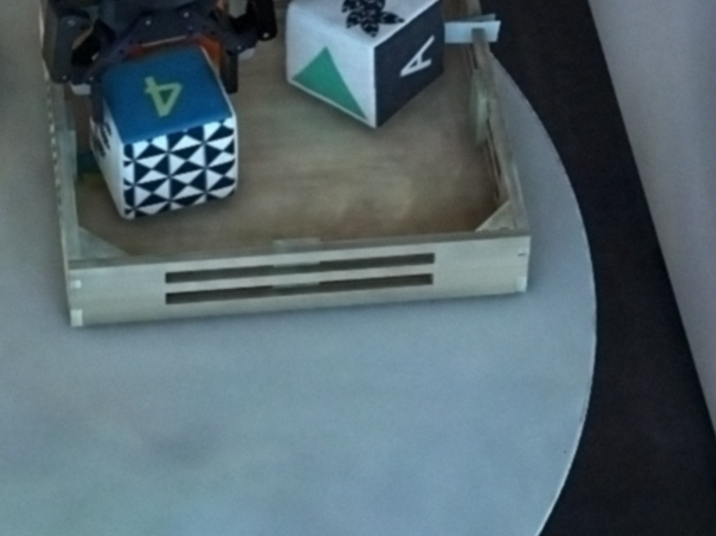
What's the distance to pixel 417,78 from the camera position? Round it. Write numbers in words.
eight feet
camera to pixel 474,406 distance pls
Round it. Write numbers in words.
eight feet
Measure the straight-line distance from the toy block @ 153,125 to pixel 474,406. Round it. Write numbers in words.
one foot
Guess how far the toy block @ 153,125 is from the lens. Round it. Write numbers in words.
eight feet
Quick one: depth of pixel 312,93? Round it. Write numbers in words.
eight feet
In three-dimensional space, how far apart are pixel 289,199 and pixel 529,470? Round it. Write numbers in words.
one foot
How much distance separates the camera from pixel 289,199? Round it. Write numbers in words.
eight feet
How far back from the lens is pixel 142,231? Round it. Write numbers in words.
eight feet
